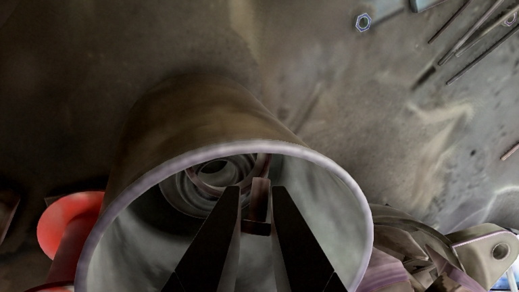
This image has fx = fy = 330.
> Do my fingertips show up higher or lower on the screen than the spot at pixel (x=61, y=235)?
The fingertips are higher in the frame.
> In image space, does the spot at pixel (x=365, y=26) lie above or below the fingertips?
The spot at pixel (x=365, y=26) appears above the fingertips in the picture.
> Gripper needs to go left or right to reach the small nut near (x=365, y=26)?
The answer is right.
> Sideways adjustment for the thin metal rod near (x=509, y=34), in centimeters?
Probably 16.1 cm to the right.
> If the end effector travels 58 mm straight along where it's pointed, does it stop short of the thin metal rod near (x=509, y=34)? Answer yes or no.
yes
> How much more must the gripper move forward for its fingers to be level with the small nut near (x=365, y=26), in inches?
Approximately 4.3 in.
